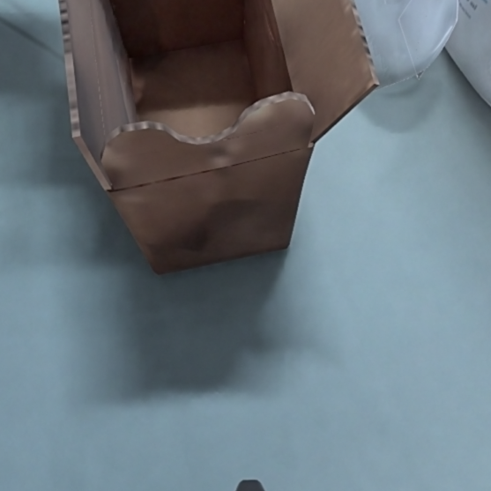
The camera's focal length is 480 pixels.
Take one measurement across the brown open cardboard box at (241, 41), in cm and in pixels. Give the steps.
Real span: about 14.3 cm
Endpoints: (65, 62), (363, 28)
Span in pixels = sqrt((363 - 65)^2 + (62 - 28)^2) = 300 px
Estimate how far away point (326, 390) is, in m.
0.36
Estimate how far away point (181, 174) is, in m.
0.25
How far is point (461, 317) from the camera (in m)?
0.38
